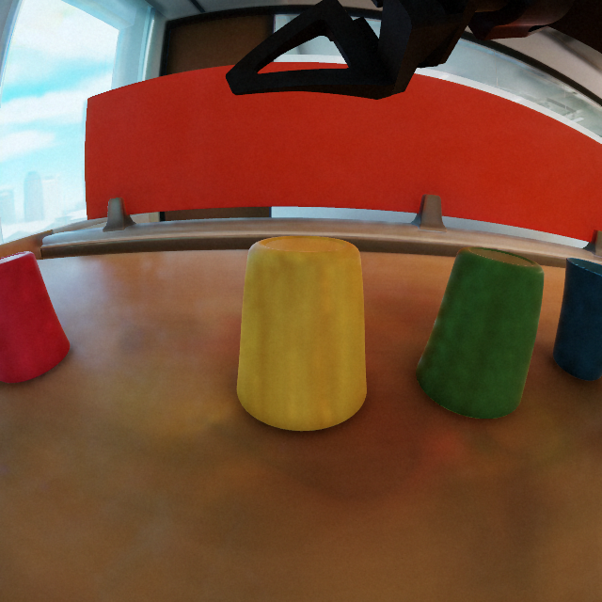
<question>When you look at this picture and think about how far things are from the camera, which would you say is nearer, point x=593, y=169 or the green plastic cup at x=474, y=330?</question>
<answer>the green plastic cup at x=474, y=330</answer>
<question>Estimate how far the yellow plastic cup at x=304, y=390 lies from the green plastic cup at x=474, y=330 in the physical scene. Measure in inches.</question>
<answer>~3.5 inches</answer>
<question>I'd like the distance from the camera to the yellow plastic cup at x=304, y=390. Measure in inches.</question>
<answer>~5.1 inches</answer>
<question>Is point x=481, y=567 at a shallower depth than point x=288, y=49? (Y/N)</question>
<answer>Y</answer>
<question>What's the depth to point x=90, y=116 (inches)?</question>
<answer>~18.3 inches</answer>
<question>I'd like the distance from the camera to point x=172, y=121. Measure in inches.</question>
<answer>~19.2 inches</answer>
<question>How far does point x=447, y=363 lie from the point of view of this shot (inches)?</question>
<answer>~5.7 inches</answer>
